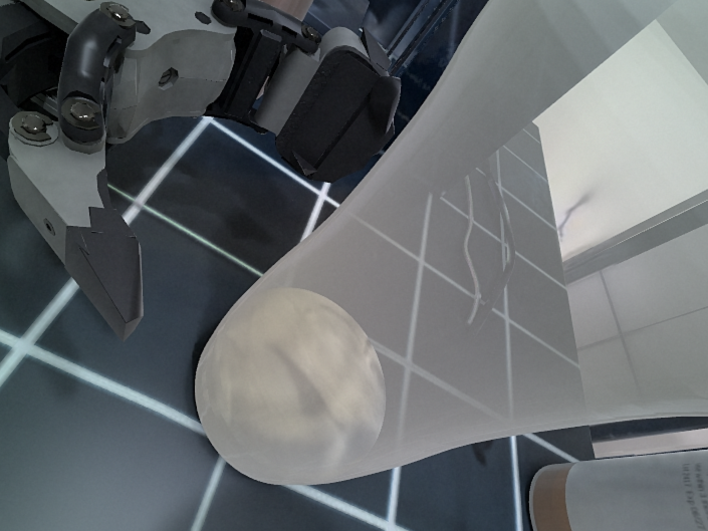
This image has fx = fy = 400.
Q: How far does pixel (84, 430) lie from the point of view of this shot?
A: Estimated at 14.3cm.
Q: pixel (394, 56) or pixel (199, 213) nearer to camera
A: Should be pixel (199, 213).
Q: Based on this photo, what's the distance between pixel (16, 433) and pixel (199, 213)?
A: It comes to 14.4cm.
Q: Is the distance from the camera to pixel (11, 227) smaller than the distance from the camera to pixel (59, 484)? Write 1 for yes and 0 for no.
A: 0
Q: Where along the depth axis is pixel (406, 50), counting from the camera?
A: Roughly 38.6cm from the viewpoint.
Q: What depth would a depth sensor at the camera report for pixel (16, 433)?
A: Depth: 13.0cm.
